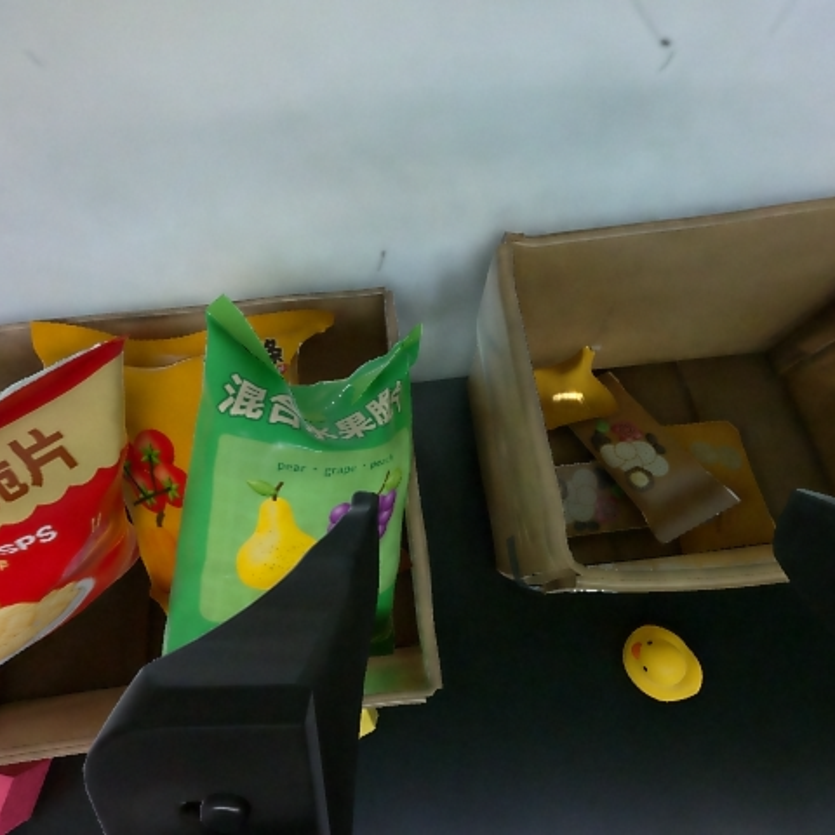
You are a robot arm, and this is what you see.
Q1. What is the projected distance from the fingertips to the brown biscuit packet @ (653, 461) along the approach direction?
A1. About 204 millimetres.

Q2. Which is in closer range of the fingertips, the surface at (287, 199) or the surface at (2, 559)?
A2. The surface at (287, 199).

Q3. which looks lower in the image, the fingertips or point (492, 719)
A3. Point (492, 719) is lower in the image.

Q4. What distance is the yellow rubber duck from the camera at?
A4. Depth: 312 millimetres.

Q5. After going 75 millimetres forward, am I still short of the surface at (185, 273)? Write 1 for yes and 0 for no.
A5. 1

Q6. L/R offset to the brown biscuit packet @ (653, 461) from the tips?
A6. 132 millimetres to the right to line up with the brown biscuit packet @ (653, 461).

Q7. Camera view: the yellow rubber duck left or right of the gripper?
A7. right

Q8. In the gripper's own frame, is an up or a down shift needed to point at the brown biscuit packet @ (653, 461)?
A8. To aim directly at the brown biscuit packet @ (653, 461), the end effector must shift, in its own frame, down.

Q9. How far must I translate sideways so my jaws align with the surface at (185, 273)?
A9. Probably 163 millimetres to the left.

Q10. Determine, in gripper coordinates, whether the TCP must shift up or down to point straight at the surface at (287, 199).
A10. In the gripper's own frame, the vertical direction toward the surface at (287, 199) is up.

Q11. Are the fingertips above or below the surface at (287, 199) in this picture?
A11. The fingertips appear below the surface at (287, 199) in the picture.

